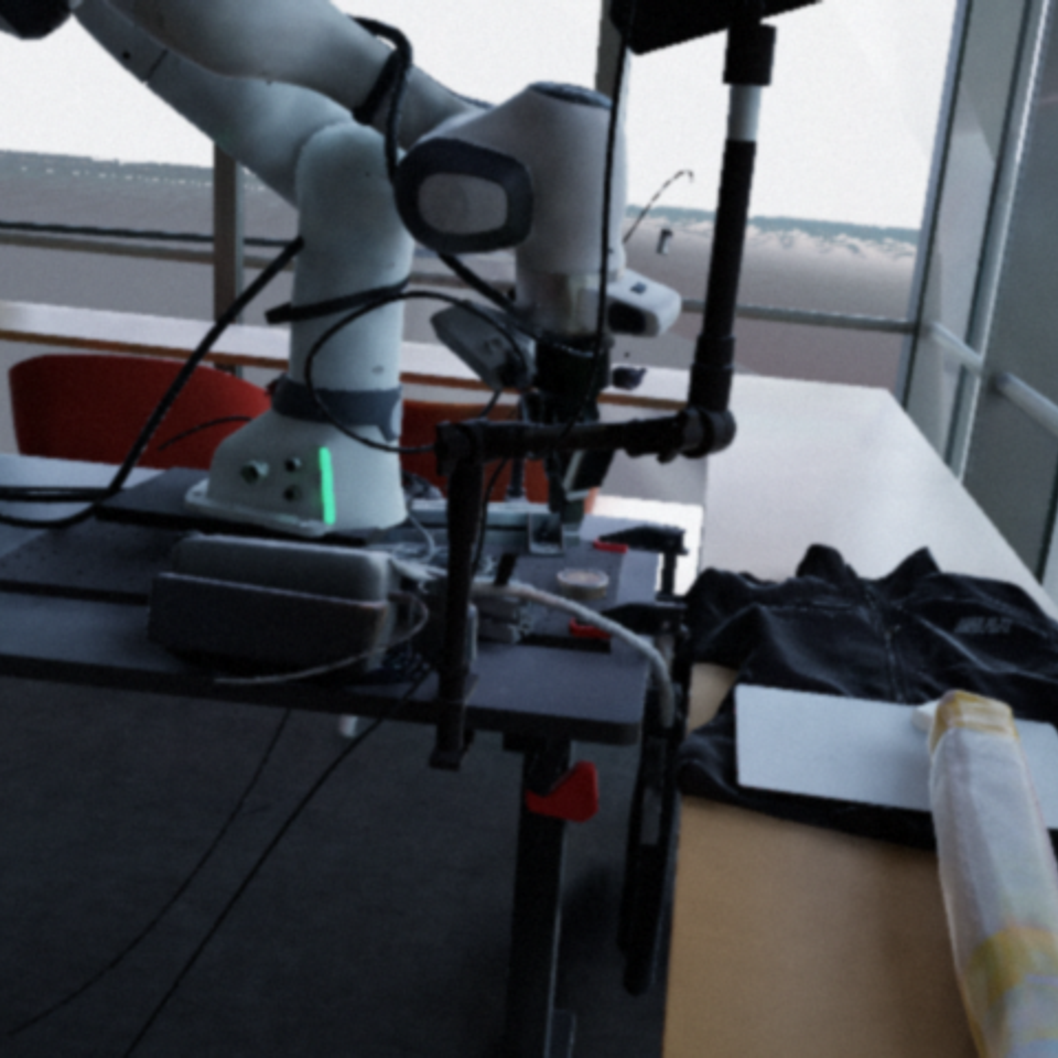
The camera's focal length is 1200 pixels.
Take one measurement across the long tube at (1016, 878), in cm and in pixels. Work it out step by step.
Physical size ~ 7.6 cm
Opposite edges: (945, 901), (1057, 866)
Size in the image = sqrt((1057 - 945)**2 + (901 - 866)**2) = 117 px
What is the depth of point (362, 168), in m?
1.040
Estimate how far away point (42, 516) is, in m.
1.360
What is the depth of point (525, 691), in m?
1.018
